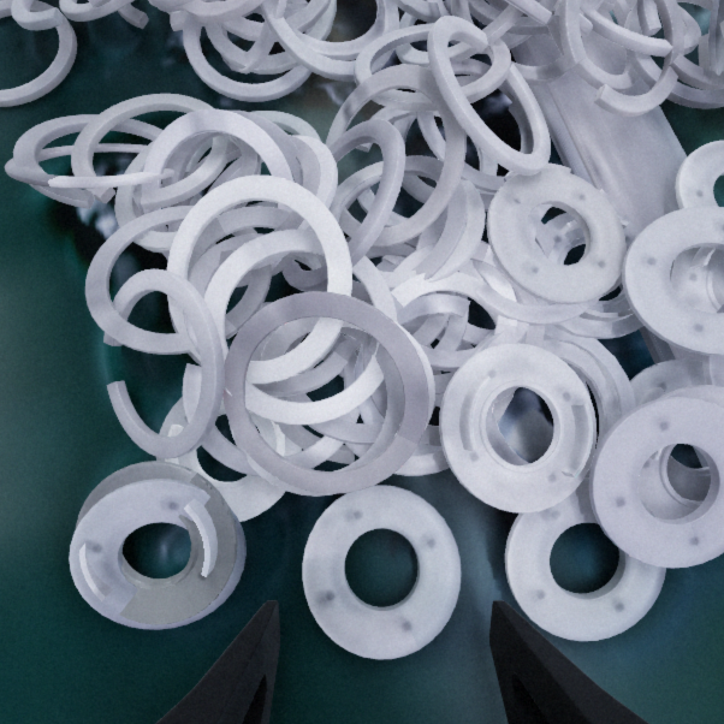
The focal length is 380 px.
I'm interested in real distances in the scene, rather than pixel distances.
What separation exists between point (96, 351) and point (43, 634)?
0.281 ft

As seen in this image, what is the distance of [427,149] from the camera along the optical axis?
0.486ft

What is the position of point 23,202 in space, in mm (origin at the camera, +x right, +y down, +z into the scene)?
(-126, -59, 142)

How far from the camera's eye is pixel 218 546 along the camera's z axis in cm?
10.7

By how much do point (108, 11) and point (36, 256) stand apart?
0.301 feet

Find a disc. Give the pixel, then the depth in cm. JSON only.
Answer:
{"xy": [326, 550], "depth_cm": 11.2}

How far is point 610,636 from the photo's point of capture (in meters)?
0.11

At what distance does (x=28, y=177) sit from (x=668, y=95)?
0.21m

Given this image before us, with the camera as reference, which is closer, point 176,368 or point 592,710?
point 592,710

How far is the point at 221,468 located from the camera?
0.12m

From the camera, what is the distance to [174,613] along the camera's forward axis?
108 mm

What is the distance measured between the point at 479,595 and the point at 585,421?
6.1 cm

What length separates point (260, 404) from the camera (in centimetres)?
9.8

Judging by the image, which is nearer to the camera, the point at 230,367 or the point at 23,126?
the point at 230,367

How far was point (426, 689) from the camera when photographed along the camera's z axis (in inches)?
4.39

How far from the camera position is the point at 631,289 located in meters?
0.11

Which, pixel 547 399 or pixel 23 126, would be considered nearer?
pixel 547 399

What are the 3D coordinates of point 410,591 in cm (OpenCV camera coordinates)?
(1.5, 6.9, 11.7)

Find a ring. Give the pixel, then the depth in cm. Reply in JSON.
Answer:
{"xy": [262, 450], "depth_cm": 9.9}
